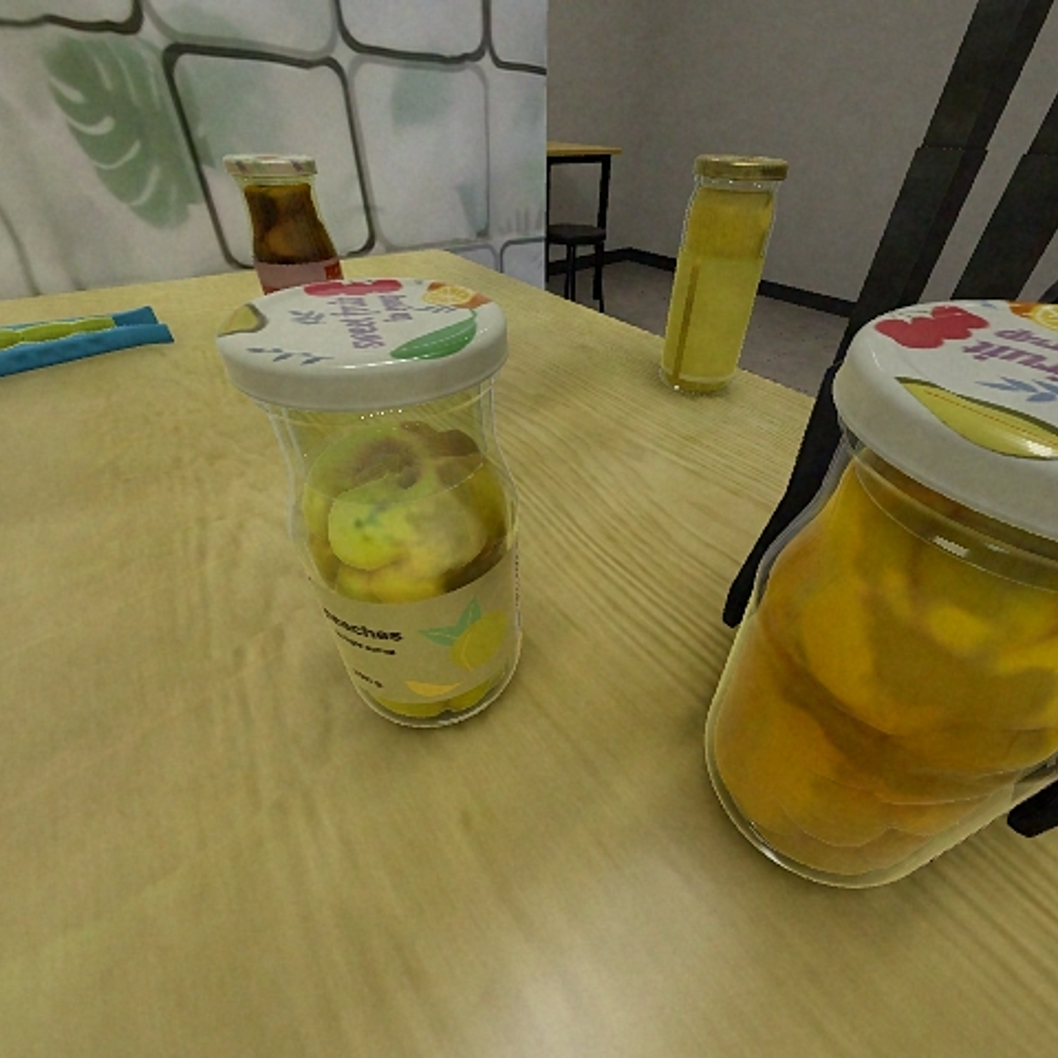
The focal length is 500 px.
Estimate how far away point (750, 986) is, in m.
0.121
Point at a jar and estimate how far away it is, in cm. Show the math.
Position in the image: (389, 589)
Edges: (304, 567), (517, 536)
Size in the image = √((517 − 304)² + (567 − 536)²) = 215 px
True size ≈ 5.3 cm
Depth = focal length × true size ÷ size in the image = 500 × 5.3 ÷ 215 = 12.3 cm
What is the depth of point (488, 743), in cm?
16.5
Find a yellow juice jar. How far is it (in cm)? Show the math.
Position in the image: (717, 272)
Edges: (674, 277), (755, 291)
Size in the image = √((755 − 674)² + (291 − 277)²) = 82 px
True size ≈ 5.4 cm
Depth = focal length × true size ÷ size in the image = 500 × 5.4 ÷ 82 = 32.9 cm
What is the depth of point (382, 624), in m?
0.127
